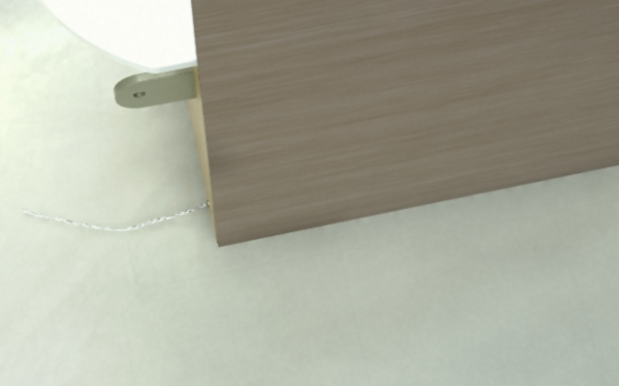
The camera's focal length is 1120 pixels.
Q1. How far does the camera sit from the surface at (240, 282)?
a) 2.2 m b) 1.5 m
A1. b)

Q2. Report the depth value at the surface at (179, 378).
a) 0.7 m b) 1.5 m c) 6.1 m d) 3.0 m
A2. b)

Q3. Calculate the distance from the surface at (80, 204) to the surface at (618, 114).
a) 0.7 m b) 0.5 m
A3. a)

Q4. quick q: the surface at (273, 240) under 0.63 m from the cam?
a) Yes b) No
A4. b)

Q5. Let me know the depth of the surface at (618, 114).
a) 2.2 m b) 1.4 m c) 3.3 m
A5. b)

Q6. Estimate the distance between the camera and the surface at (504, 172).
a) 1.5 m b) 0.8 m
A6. a)

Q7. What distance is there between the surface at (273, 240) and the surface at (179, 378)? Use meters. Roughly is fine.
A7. 0.2 m

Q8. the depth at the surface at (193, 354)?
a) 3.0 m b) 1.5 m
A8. b)

